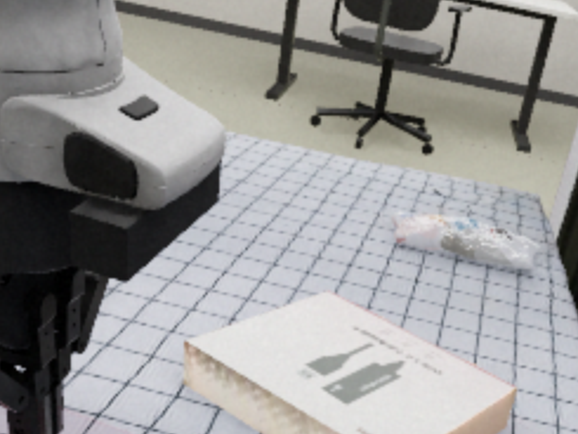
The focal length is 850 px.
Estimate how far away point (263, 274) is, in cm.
88.4
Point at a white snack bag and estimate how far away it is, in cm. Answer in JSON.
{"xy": [513, 253], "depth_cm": 101.5}
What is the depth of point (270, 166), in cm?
121.7
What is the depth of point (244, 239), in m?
0.96
